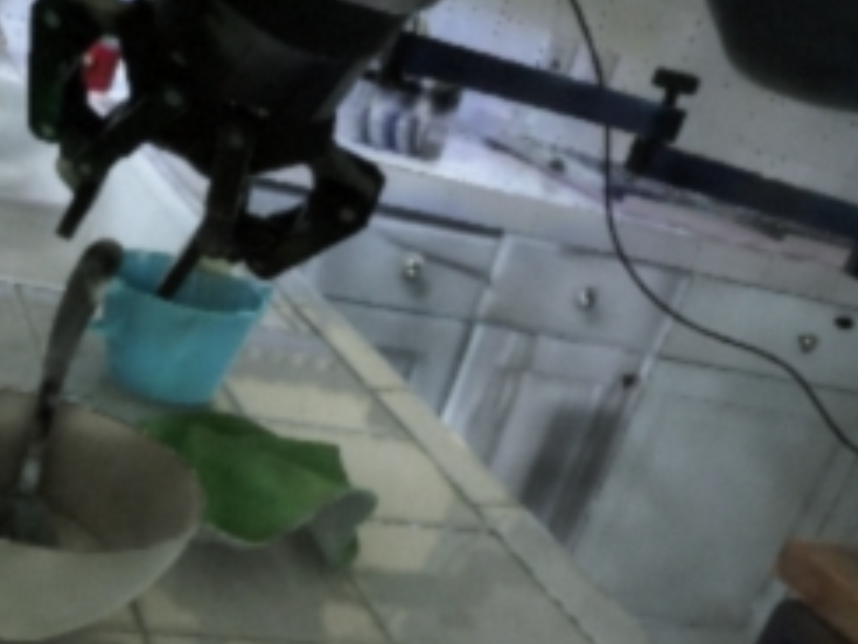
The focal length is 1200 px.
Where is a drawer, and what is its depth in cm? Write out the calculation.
Pixel: (523, 278)
Edge pixels: (568, 339), (586, 249)
Size in the image = √((586 - 568)² + (339 - 249)²) = 92 px
Actual size ≈ 14.9 cm
Distance from the camera = focal length × actual size / size in the image = 1200 × 14.9 / 92 = 194.3 cm
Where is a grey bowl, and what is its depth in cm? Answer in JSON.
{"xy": [141, 505], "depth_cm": 48.3}
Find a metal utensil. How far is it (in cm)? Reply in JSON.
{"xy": [15, 509], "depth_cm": 47.3}
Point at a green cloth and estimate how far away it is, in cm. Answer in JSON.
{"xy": [264, 505], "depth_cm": 53.2}
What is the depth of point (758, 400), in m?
2.166
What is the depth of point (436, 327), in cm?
188.0
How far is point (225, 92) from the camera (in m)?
0.379
